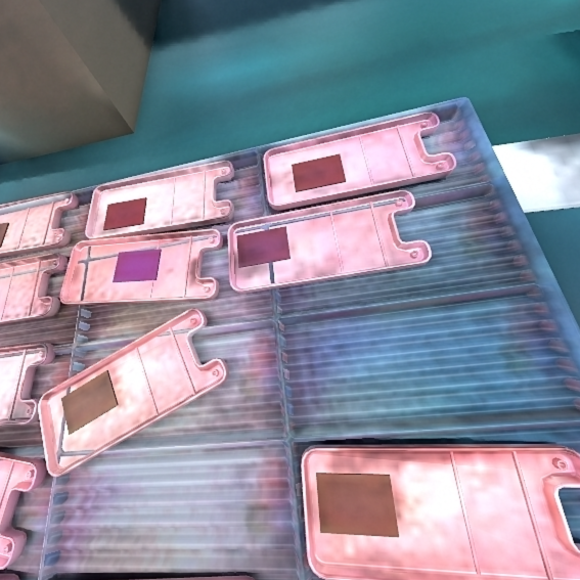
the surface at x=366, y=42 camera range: 7.9 in
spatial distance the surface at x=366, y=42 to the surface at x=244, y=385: 10.9 in
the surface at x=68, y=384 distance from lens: 4.6 in
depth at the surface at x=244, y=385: 4.3 in
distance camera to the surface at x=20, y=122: 7.4 in
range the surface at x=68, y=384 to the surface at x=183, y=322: 2.8 in
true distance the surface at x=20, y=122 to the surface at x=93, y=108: 2.6 in
